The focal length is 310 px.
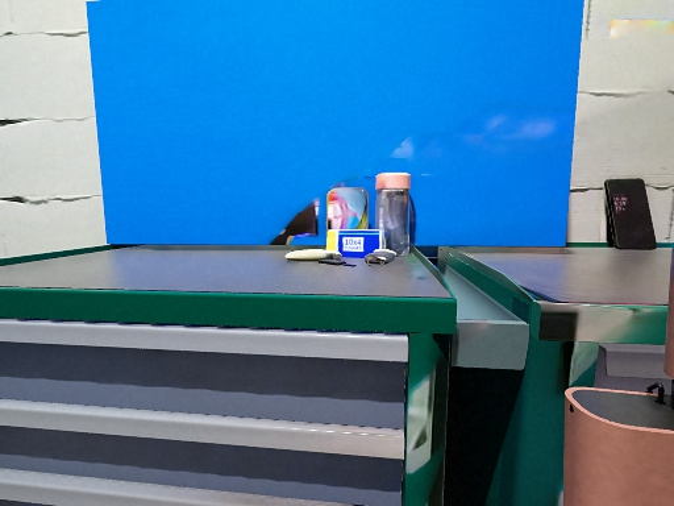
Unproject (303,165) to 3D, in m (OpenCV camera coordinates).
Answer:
(-0.070, -0.183, 0.647)

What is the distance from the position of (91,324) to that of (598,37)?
104.3 centimetres

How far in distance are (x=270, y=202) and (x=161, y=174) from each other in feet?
0.837

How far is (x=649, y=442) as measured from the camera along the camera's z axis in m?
0.169

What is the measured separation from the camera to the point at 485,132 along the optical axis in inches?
23.67

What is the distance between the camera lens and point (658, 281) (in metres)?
0.371

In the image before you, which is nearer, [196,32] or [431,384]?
[431,384]

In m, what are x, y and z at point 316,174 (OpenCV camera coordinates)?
(-0.043, -0.164, 0.646)

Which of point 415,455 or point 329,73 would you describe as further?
point 329,73

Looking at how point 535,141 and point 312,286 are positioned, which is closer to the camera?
point 312,286

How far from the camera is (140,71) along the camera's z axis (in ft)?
2.179

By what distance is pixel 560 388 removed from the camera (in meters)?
0.296

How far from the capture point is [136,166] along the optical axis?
68.9 cm

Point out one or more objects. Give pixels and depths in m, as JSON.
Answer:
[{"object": "black phone", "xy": [625, 224], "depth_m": 0.662}, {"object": "clear plastic bottle", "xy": [391, 215], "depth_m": 0.573}]

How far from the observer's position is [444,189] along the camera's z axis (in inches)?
24.46

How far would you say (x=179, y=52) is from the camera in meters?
0.650

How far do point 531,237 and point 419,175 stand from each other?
25.2 cm

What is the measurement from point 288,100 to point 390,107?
207mm
